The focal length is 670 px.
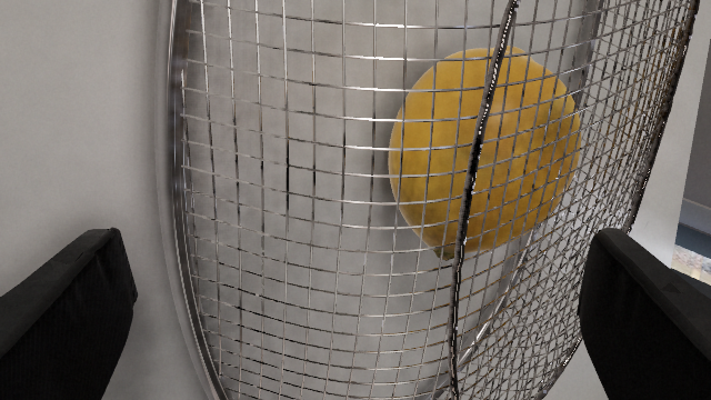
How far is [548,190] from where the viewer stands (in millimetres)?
192

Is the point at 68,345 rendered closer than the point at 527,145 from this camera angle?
Yes

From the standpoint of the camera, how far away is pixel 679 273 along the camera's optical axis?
1228 mm

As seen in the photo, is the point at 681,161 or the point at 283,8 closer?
the point at 283,8

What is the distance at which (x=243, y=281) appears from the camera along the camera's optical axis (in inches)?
7.82

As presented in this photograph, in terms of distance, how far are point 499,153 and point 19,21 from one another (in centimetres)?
12.1

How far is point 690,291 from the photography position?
113mm

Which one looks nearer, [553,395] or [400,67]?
[400,67]

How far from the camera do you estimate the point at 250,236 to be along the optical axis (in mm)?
193

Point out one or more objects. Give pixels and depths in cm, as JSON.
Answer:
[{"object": "silver wire mesh basket", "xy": [169, 115], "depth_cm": 14.9}]

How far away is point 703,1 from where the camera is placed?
0.40m

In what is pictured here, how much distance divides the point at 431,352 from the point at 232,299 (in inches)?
5.46

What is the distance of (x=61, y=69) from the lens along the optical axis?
5.34 inches

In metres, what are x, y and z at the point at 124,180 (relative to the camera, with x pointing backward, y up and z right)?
(-0.156, 0.005, -0.054)

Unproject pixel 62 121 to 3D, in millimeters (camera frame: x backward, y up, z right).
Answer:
(-140, 16, -61)

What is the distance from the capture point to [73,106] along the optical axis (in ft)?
0.46

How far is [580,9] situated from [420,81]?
12.4 centimetres

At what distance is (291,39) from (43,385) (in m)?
0.10
